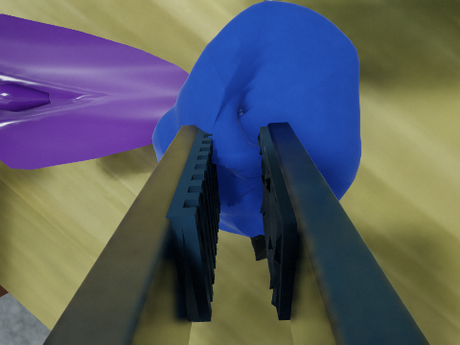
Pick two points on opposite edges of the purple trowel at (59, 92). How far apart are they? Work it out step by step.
Actual size ≈ 6.7 cm
Edges: (37, 168), (79, 30)
Size in pixels = sqrt((79 - 37)^2 + (168 - 30)^2) = 144 px
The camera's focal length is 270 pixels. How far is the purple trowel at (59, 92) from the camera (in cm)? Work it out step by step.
Depth = focal length * actual size / size in pixels = 270 * 6.7 / 144 = 12.6 cm
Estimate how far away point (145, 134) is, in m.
0.134
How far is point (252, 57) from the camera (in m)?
0.074
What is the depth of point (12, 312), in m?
1.185
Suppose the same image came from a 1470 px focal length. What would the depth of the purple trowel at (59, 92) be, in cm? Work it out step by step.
Depth = focal length * actual size / size in pixels = 1470 * 6.7 / 144 = 68.4 cm
